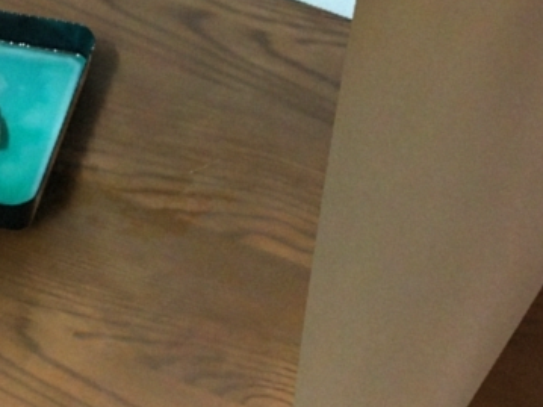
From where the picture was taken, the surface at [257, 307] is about 6.8 ft away.
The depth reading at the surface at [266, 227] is 7.0 ft.
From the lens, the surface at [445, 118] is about 5.1 ft away.
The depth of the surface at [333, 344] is 5.0 ft.
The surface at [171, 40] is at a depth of 7.7 ft.
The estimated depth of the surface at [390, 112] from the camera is 4.7 ft.
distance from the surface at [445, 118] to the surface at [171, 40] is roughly 2.6 ft
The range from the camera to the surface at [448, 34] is 4.9 ft.
